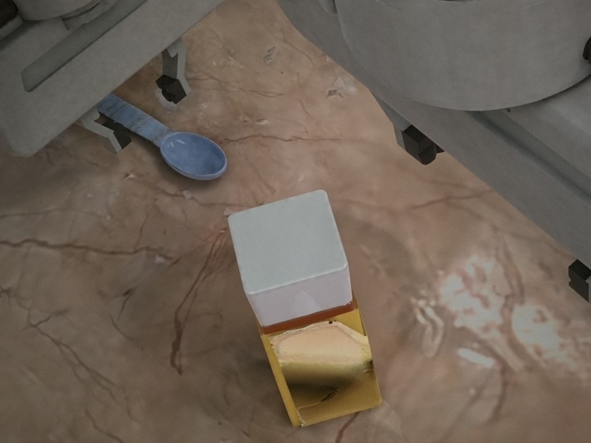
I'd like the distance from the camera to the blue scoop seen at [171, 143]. About 877 millimeters.
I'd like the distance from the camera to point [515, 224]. About 792 millimeters.
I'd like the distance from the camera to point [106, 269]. About 826 millimeters.
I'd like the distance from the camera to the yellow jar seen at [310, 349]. About 665 millimeters.
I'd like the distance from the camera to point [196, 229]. About 833 millimeters.
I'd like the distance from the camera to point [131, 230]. About 842 millimeters.
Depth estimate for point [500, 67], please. About 319 millimeters.
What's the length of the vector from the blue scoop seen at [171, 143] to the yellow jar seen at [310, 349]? About 265 millimeters.
